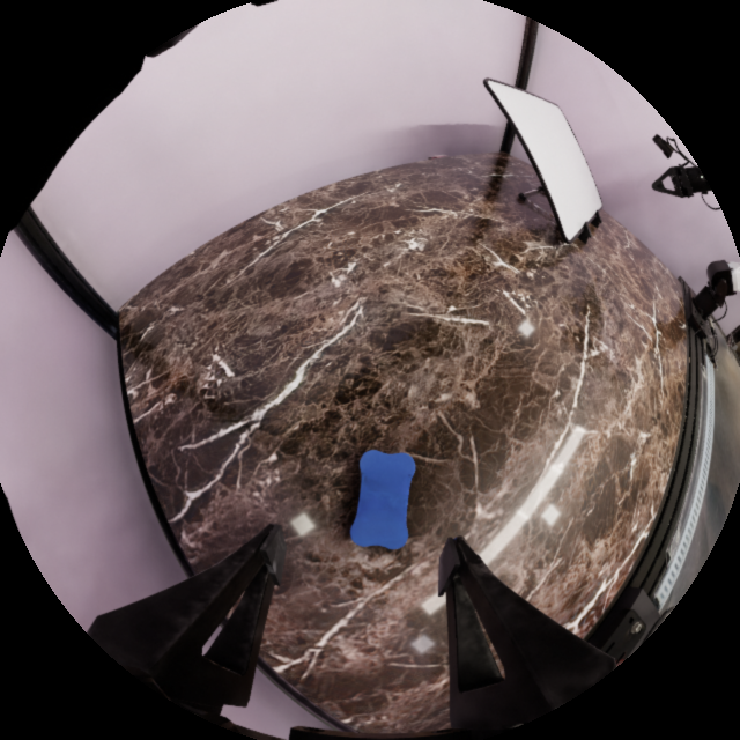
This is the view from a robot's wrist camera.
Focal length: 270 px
the whiteboard seen at 554,163 camera range:
27.9cm
spatial distance the whiteboard seen at 554,163 to the point at 267,470:
59.5cm
viewer distance to the blue eraser seen at 387,511:
16.3cm
the point at 659,385 z distance from camera:
21.6cm
the point at 454,234 observed depth:
32.7cm
the point at 283,542 camera range:
8.5cm
shallower of the point at 563,167 and the point at 375,487:
the point at 375,487
